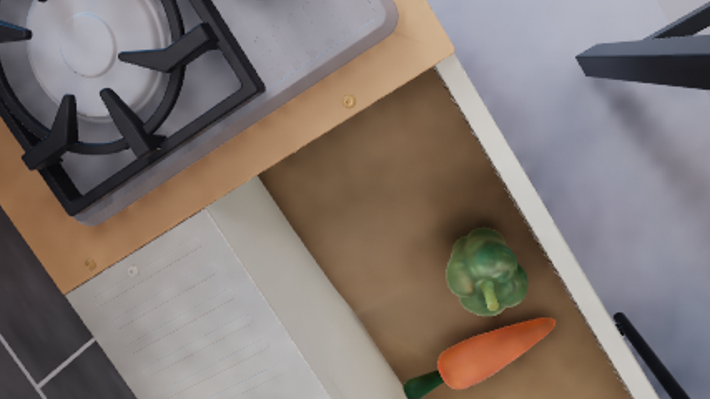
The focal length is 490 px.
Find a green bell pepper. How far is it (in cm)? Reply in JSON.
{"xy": [479, 291], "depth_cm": 31.0}
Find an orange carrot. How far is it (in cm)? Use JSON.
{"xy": [478, 364], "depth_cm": 34.7}
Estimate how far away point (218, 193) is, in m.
0.275
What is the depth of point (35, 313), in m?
0.286
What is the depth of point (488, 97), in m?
0.745
